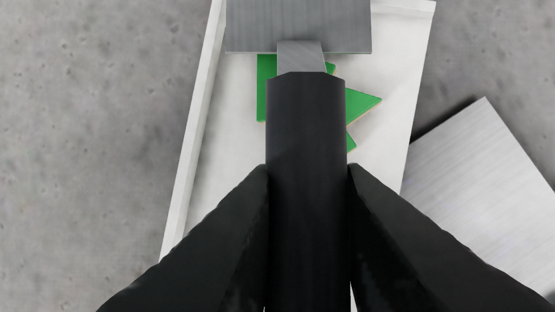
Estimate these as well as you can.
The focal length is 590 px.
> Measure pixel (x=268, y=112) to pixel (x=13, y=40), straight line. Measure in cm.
15.3 cm.
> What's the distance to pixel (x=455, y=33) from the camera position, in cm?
19.1 cm.
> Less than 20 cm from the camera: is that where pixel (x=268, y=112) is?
Yes.
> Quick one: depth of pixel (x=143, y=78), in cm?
20.6 cm.
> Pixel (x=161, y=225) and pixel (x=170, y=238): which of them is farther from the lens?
Pixel (x=161, y=225).
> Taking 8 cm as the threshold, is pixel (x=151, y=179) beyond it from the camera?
Yes.
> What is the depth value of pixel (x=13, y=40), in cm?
21.5 cm.
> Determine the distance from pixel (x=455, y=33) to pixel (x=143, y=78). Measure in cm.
10.7 cm.
